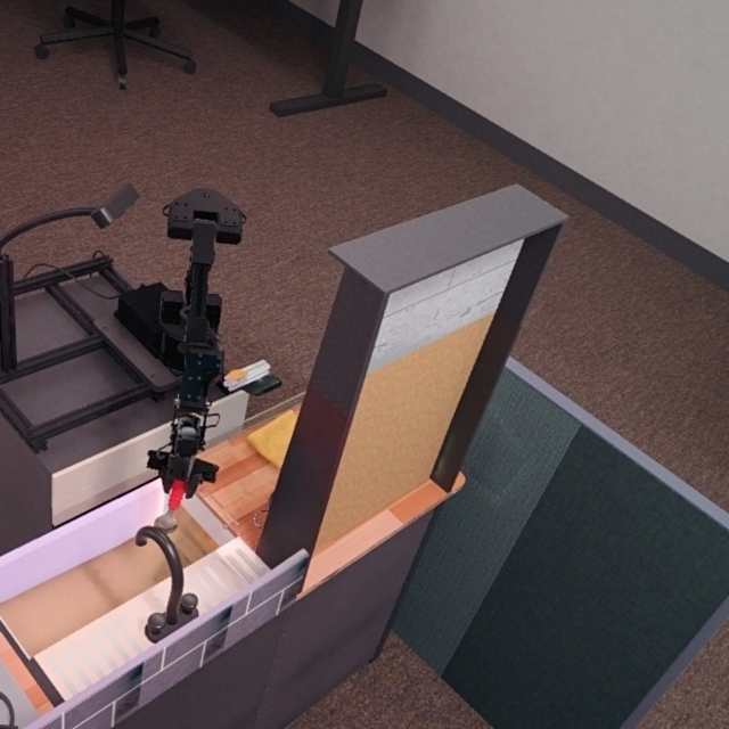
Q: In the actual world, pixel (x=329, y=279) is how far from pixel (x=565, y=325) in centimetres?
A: ~79 centimetres
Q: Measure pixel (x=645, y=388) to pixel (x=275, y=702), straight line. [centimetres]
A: ~167 centimetres
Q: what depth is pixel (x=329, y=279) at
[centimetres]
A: ~276 centimetres
